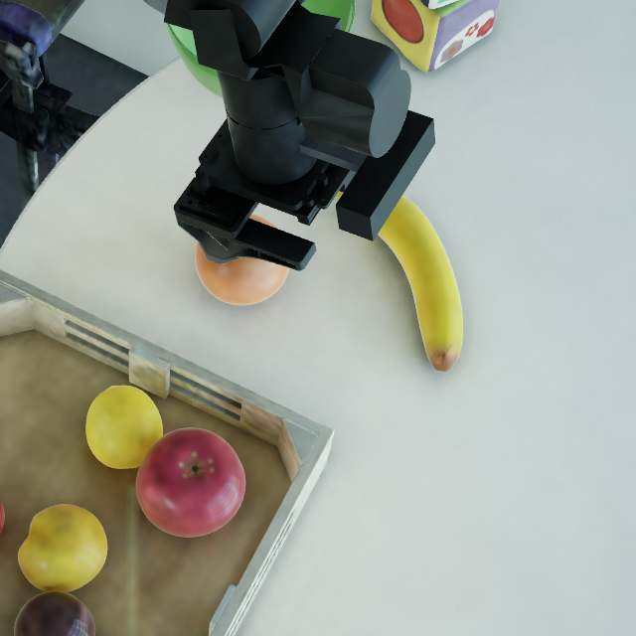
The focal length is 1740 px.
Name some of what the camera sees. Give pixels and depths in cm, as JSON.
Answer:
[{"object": "large red apple", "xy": [184, 479], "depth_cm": 118.7}, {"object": "yellow banana", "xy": [442, 286], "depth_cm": 131.8}, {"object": "yellow lemon", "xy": [117, 424], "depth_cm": 122.3}]

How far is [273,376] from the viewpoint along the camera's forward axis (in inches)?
51.75

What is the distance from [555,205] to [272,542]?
39.7 cm

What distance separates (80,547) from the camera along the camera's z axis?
46.27 inches

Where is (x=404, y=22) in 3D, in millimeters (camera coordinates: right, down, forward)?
(72, -244, 1441)

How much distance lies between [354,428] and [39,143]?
15.82 inches

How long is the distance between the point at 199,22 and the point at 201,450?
313 millimetres

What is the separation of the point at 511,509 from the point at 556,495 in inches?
1.43

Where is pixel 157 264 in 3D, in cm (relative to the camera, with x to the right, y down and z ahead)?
(-12.4, -4.1, 135.1)

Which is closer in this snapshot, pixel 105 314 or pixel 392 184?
pixel 392 184

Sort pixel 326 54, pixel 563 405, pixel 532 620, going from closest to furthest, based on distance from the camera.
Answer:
pixel 326 54
pixel 532 620
pixel 563 405

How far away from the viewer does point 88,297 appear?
52.44 inches

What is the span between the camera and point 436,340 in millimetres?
1310

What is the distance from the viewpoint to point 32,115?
1470 millimetres

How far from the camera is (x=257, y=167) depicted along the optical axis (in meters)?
1.153

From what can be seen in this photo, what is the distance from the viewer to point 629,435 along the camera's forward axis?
1318 millimetres

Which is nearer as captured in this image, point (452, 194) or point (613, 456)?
point (613, 456)

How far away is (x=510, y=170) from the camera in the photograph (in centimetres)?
142.3
